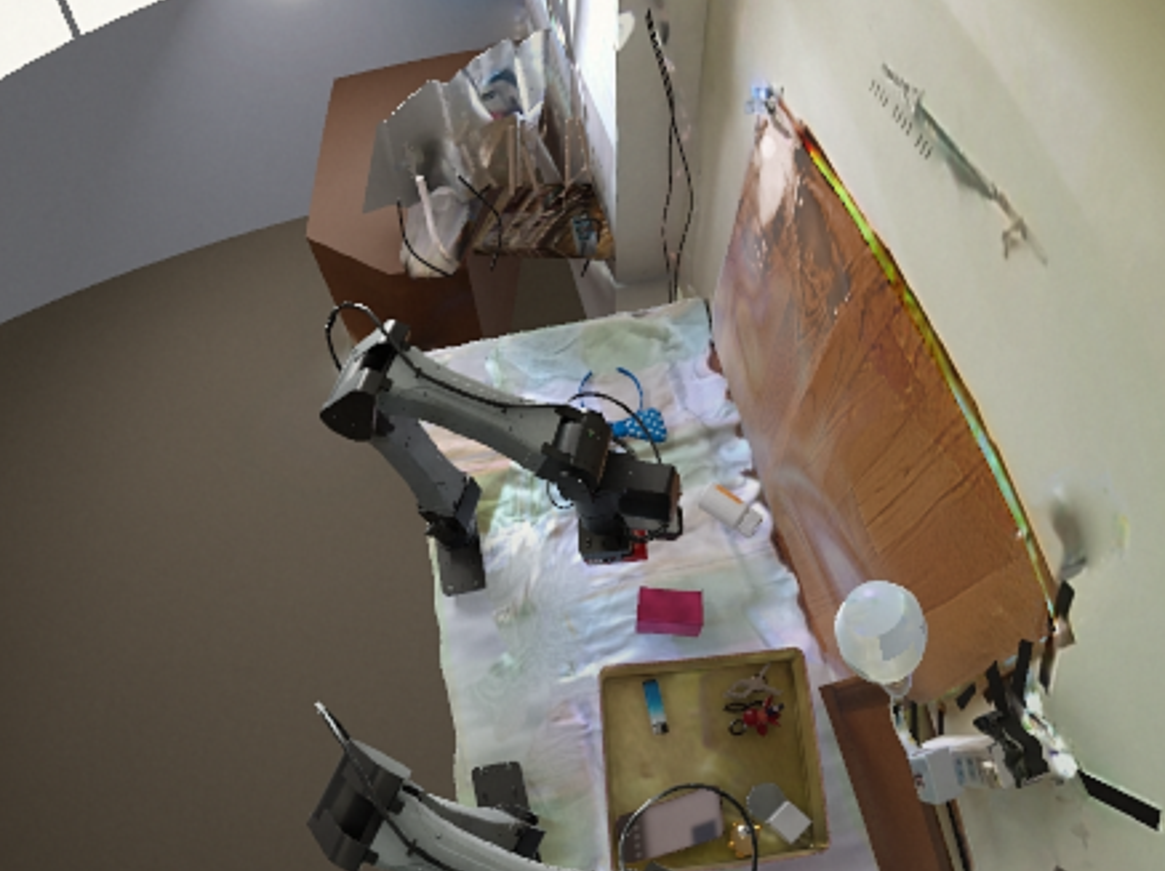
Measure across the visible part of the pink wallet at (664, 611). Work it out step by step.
Actual size ≈ 9.6 cm
Opposite edges: (637, 610), (703, 613)
Apparent size = sqrt((703 - 637)^2 + (613 - 610)^2) = 66 px
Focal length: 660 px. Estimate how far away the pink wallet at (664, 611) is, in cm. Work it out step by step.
Depth = focal length * actual size / apparent size = 660 * 9.6 / 66 = 96.0 cm
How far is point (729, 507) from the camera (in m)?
1.002
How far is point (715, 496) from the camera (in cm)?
101.1
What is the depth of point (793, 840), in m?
0.769
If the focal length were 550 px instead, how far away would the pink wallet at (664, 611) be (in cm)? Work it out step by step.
Depth = focal length * actual size / apparent size = 550 * 9.6 / 66 = 80.0 cm
